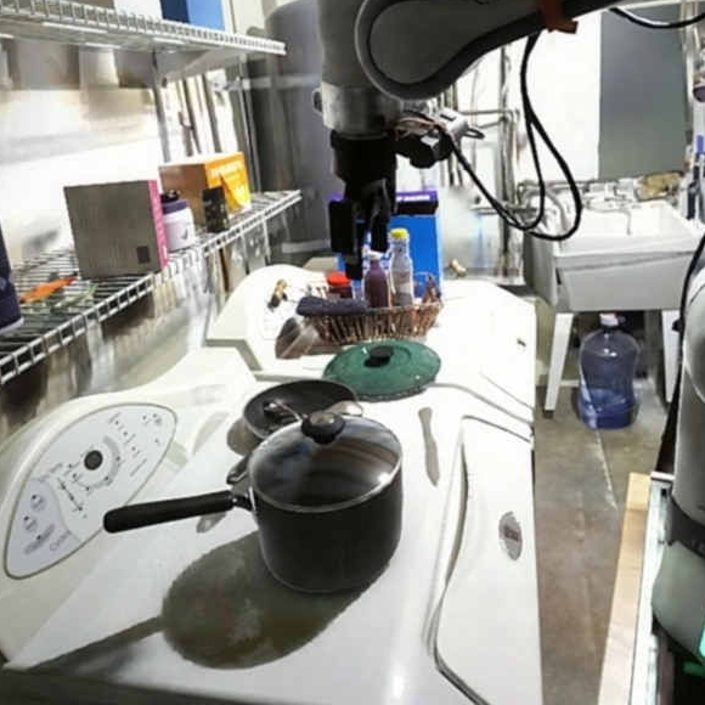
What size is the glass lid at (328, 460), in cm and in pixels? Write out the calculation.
Physical span: about 18.9 cm
Opposite edges: (255, 493), (393, 433)
Span in the image = sqrt((393 - 255)^2 + (493 - 433)^2) = 150 px
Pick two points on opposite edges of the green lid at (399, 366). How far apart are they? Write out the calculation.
Physical span: about 24.0 cm
Opposite edges: (324, 373), (442, 363)
Span in the image = sqrt((442 - 324)^2 + (373 - 363)^2) = 118 px
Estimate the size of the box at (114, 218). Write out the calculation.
Physical span: about 14.5 cm
Opposite edges: (111, 182), (121, 274)
Span in the image = sqrt((121 - 111)^2 + (274 - 182)^2) = 93 px
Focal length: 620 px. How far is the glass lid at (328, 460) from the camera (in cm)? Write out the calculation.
Distance from the camera = focal length * physical span / span in the image = 620 * 18.9 / 150 = 78.1 cm
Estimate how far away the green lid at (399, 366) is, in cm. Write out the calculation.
Distance from the camera = focal length * physical span / span in the image = 620 * 24.0 / 118 = 126.1 cm
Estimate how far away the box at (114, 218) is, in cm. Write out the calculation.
Distance from the camera = focal length * physical span / span in the image = 620 * 14.5 / 93 = 96.7 cm
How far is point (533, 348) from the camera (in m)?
1.548
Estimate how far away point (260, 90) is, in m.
2.354
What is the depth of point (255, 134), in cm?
229.9
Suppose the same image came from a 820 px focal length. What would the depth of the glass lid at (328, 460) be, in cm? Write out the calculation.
Distance from the camera = focal length * physical span / span in the image = 820 * 18.9 / 150 = 103.3 cm
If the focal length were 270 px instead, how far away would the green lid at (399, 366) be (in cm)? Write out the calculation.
Distance from the camera = focal length * physical span / span in the image = 270 * 24.0 / 118 = 54.9 cm
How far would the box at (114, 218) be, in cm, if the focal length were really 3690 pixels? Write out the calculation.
Distance from the camera = focal length * physical span / span in the image = 3690 * 14.5 / 93 = 575.3 cm
